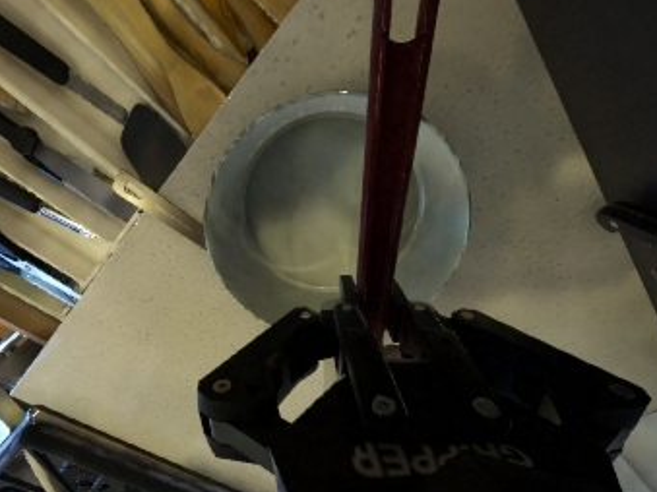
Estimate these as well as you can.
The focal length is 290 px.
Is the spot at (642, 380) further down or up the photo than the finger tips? The spot at (642, 380) is further down in the photo.
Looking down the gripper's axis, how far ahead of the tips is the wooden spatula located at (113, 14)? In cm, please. Approx. 20.1 centimeters.
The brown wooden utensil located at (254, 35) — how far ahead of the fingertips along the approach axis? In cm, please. Something like 18.2 centimeters.
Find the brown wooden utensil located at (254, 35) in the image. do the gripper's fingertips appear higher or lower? The gripper's fingertips are lower in the image.
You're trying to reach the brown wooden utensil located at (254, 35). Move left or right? It's left for the brown wooden utensil located at (254, 35).
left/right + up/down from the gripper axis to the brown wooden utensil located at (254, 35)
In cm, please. The sideways and vertical offset from the gripper's axis to the brown wooden utensil located at (254, 35) is 8.7 centimeters to the left and 17.7 centimeters up.
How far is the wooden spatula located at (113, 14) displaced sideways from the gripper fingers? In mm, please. Around 226 millimeters to the left.
